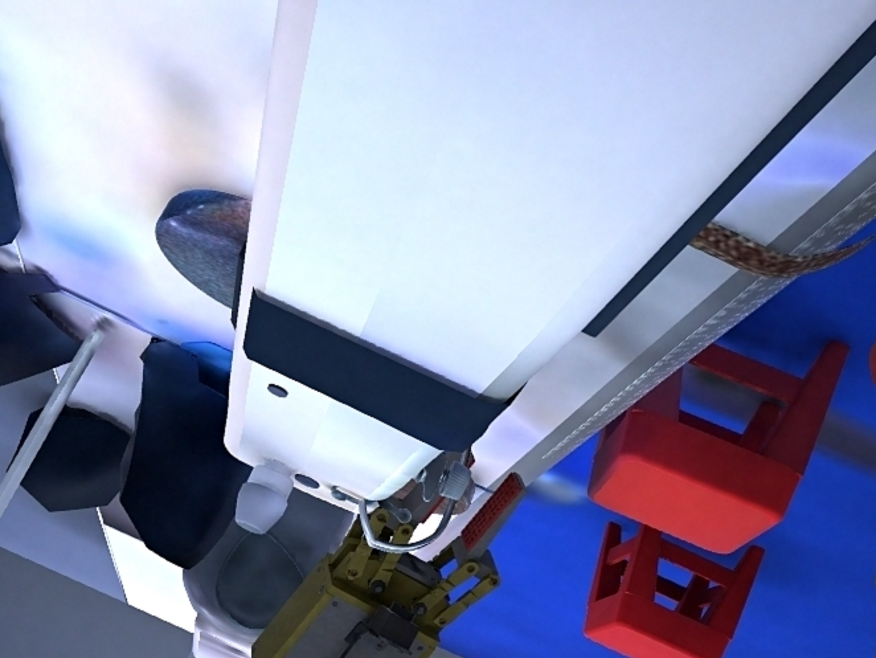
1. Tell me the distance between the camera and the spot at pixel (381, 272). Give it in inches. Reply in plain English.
Approximately 11.4 inches.
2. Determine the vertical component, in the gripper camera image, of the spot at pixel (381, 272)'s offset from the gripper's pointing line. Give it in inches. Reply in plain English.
The spot at pixel (381, 272) is 2.6 inches down.
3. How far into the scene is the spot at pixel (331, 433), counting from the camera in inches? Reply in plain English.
Somewhere near 16.6 inches.
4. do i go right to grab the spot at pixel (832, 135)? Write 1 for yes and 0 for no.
1
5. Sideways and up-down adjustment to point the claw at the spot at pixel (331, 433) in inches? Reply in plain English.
1.2 inches to the left and 6.6 inches down, roughly.
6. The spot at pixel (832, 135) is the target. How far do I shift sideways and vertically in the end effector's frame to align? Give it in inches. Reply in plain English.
The alignment correction needed for the spot at pixel (832, 135) in gripper coordinates is 7.7 inches to the right and 3.0 inches down.
